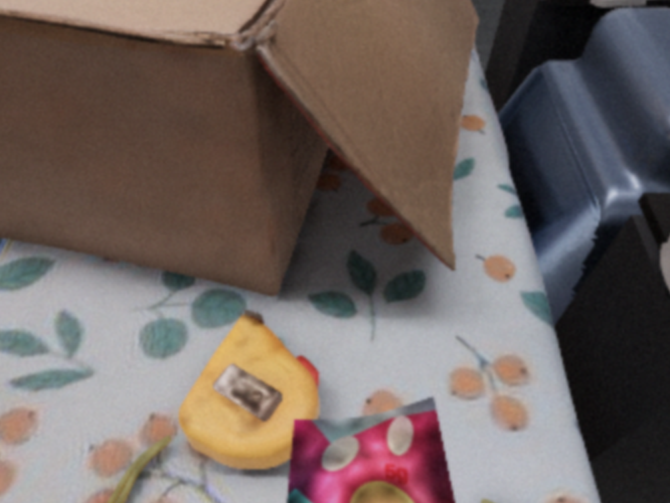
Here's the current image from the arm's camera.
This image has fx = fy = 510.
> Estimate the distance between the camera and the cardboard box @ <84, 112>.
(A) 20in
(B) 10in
B
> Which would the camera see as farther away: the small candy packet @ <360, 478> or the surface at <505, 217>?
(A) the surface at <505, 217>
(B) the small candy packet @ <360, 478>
A
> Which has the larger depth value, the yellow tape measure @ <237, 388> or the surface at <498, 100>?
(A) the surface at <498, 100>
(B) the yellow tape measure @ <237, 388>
A
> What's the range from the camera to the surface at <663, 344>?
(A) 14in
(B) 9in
A
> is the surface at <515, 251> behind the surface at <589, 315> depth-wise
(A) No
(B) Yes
A
